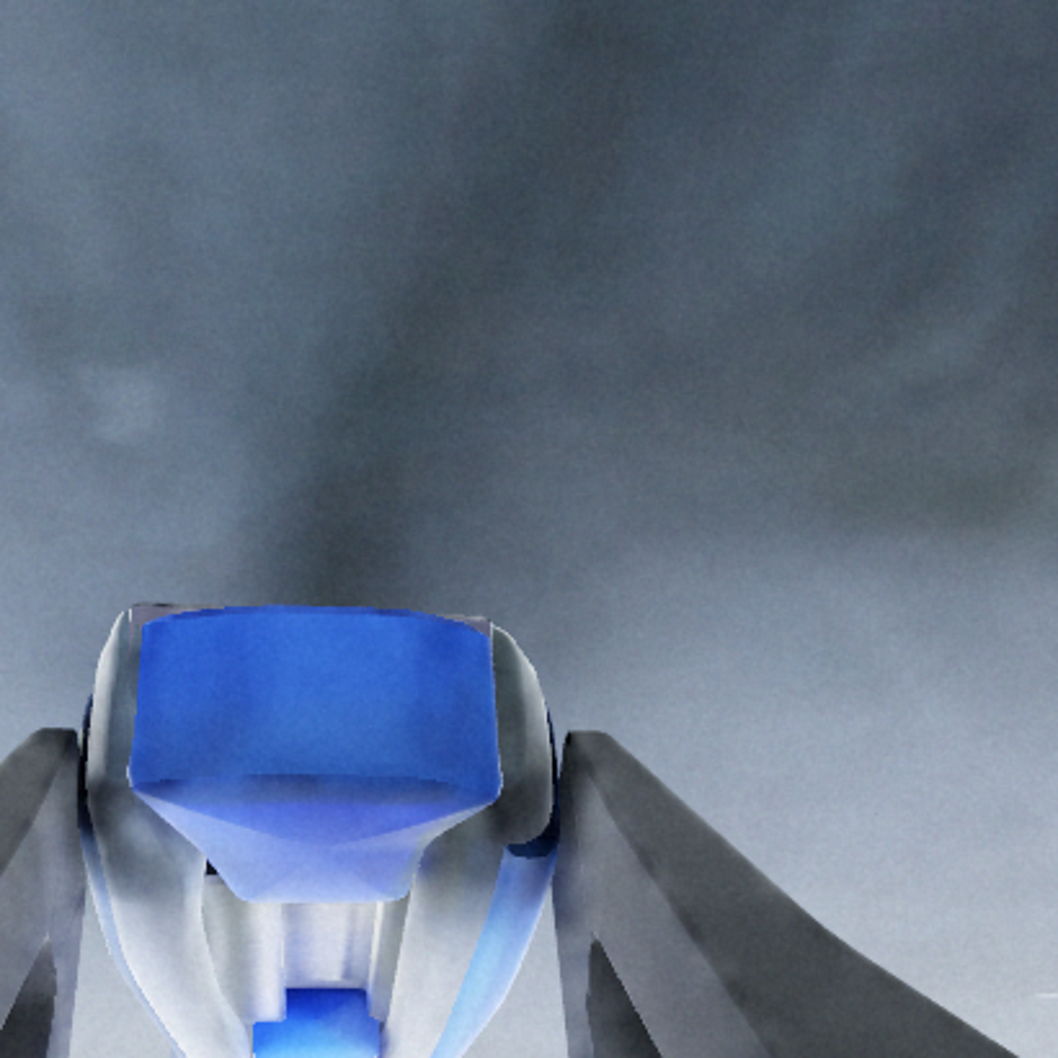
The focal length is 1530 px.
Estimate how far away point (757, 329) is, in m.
0.12
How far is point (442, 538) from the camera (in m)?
0.15
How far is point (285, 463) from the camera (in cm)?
13.7
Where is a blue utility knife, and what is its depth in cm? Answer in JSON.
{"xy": [256, 798], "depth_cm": 9.8}
